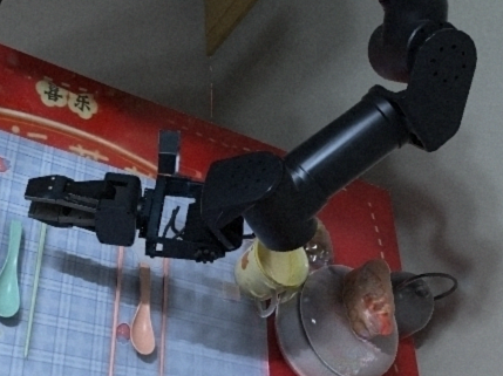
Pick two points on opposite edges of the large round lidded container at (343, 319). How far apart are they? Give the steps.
Actual size: about 19.0 cm
Edges: (308, 278), (386, 370)
Apparent size = sqrt((386 - 308)^2 + (370 - 278)^2) = 121 px
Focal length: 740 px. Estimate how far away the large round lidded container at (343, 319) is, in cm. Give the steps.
Distance = focal length * actual size / apparent size = 740 * 19.0 / 121 = 116.2 cm
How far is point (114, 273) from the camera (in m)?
1.078
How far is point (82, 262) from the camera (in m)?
1.056
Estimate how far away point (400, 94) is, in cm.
85.4
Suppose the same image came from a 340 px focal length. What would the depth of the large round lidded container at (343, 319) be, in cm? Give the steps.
Distance = focal length * actual size / apparent size = 340 * 19.0 / 121 = 53.4 cm
